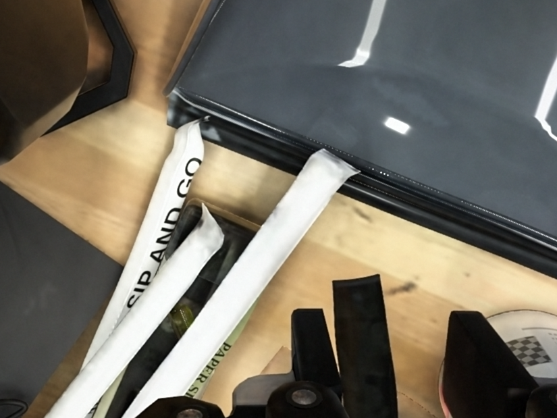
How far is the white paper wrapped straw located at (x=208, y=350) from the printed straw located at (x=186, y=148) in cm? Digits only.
9
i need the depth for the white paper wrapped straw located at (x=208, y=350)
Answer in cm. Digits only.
34
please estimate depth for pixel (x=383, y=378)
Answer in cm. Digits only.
29
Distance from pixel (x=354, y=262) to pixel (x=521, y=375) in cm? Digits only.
22
